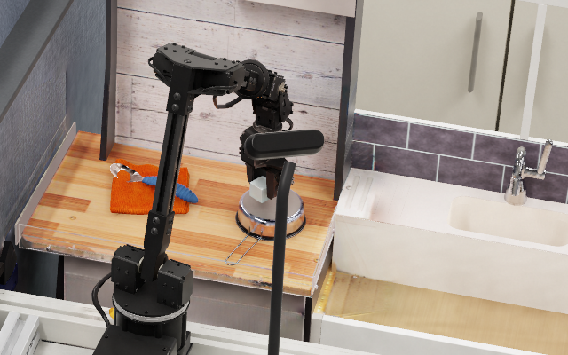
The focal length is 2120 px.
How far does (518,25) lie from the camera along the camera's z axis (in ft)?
11.27

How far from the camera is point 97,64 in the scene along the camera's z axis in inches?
126.79

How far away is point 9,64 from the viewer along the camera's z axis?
2851 mm

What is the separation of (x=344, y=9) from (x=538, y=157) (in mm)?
357

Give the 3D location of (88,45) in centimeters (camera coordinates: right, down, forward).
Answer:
(-29.1, -19.6, 314.9)

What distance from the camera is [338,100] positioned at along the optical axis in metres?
2.91

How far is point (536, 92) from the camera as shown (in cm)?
350.0

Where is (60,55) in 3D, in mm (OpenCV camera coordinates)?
(-317, -173, 3006)

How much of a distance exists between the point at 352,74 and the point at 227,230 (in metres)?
0.27

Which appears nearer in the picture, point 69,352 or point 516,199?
point 69,352

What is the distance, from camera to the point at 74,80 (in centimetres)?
310.1

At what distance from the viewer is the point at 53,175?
2.97m

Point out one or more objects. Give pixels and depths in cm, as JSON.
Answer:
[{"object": "light grey cube", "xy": [259, 193], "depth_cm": 285.1}, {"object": "spoon", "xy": [114, 170], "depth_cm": 296.0}]

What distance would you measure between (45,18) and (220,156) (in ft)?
1.03

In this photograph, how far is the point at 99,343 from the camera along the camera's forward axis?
100.80 inches

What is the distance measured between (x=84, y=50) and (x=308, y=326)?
1.886ft

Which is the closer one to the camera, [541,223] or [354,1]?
[354,1]

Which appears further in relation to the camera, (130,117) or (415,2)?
(415,2)
